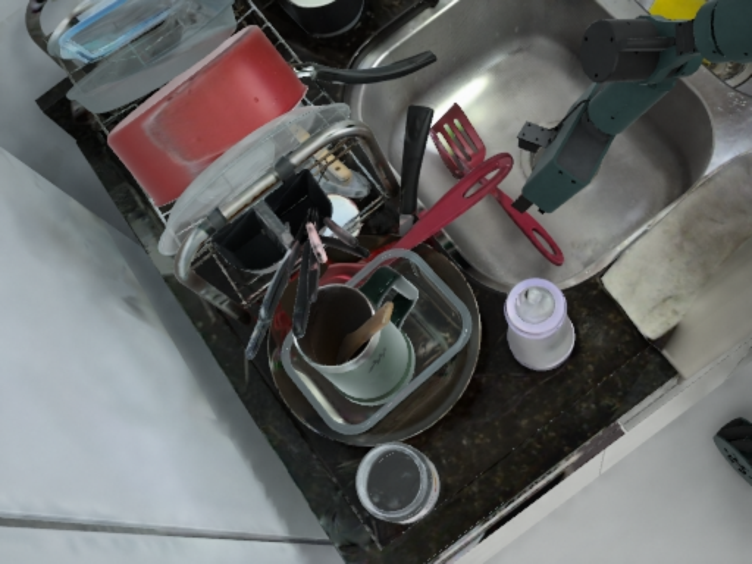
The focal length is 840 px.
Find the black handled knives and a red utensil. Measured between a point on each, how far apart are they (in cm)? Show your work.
Black handled knives: pixel (315, 243), depth ≈ 75.2 cm
Red utensil: pixel (460, 203), depth ≈ 95.0 cm
Offset in the image plane ≈ 15.9 cm
Depth offset = 95.0 - 75.2 = 19.8 cm
Distance = sqrt(offset in the image plane^2 + depth offset^2) = sqrt(15.9^2 + 19.8^2) = 25.4 cm
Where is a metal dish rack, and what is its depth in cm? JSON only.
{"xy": [385, 176], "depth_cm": 93.5}
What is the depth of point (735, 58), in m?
0.643
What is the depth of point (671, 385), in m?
0.950
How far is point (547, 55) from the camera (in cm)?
127.0
